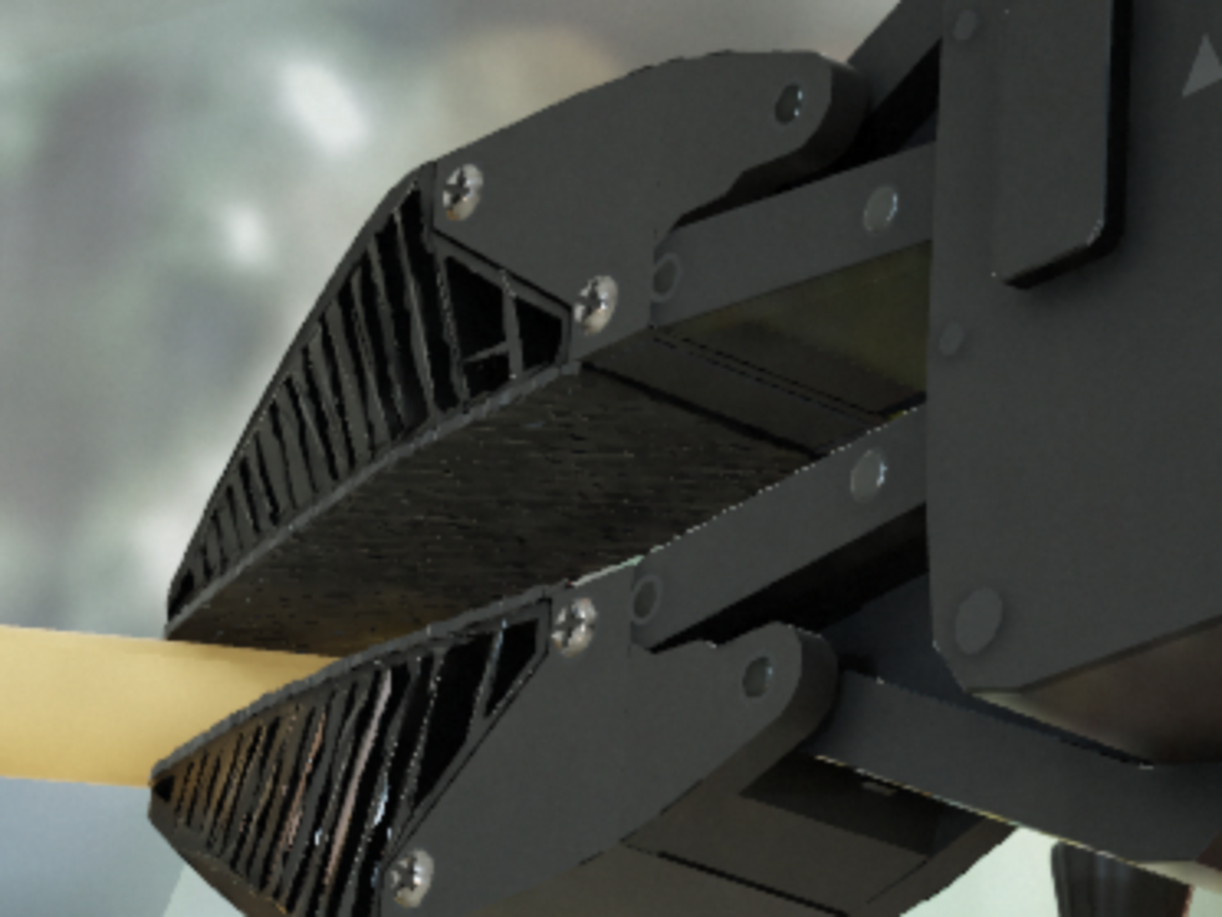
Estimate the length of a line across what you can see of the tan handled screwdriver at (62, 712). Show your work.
Real size ≈ 1.3 cm
Edge pixels: (56, 781), (70, 631)
Size in the image = sqrt((70 - 56)^2 + (781 - 631)^2) = 151 px
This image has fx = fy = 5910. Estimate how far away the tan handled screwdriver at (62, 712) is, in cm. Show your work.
Distance from the camera = focal length * real size / size in the image = 5910 * 1.3 / 151 = 50.9 cm
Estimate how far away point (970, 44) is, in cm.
40.8
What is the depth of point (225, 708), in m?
0.508
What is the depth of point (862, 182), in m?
0.437
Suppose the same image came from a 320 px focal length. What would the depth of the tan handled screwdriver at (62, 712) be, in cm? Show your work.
Distance from the camera = focal length * real size / size in the image = 320 * 1.3 / 151 = 2.8 cm
